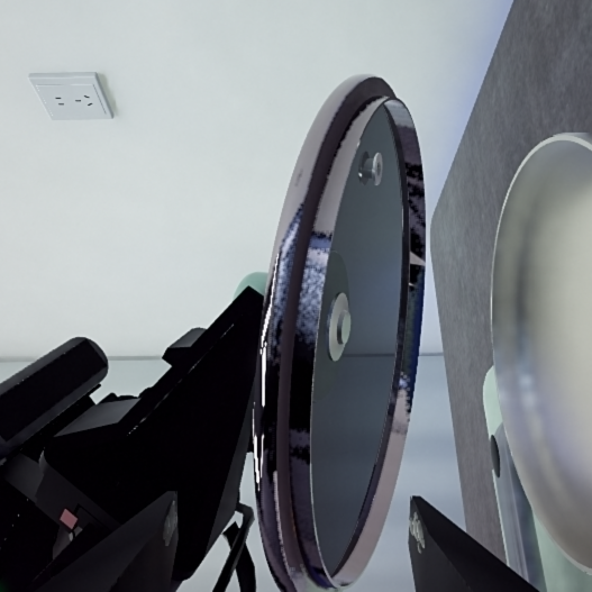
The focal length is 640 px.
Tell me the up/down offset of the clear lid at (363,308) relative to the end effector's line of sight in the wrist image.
A correction of 0.006 meters up.
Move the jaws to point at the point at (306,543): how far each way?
Jog 0.003 meters right and 0.020 meters down.
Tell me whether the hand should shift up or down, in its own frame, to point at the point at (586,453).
Go down.
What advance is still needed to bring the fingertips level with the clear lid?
The clear lid: 0.119 meters.
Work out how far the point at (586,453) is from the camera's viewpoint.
Close to 0.288 meters.
